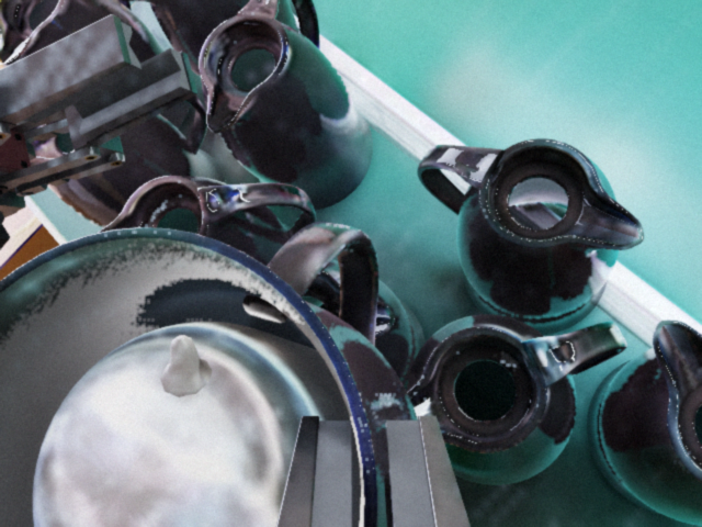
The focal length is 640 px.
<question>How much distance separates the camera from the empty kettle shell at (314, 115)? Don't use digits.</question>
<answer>Five hundred thirty-eight millimetres.</answer>
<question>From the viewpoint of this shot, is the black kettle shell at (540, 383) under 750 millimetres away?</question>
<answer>Yes.</answer>
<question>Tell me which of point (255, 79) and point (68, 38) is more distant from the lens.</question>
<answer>Point (255, 79).</answer>
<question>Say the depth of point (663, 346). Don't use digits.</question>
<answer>Three hundred eighty millimetres.</answer>
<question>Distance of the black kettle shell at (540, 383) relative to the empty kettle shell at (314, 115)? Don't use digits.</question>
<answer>Two hundred eighty-five millimetres.</answer>
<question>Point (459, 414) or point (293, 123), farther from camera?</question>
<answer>Point (293, 123).</answer>
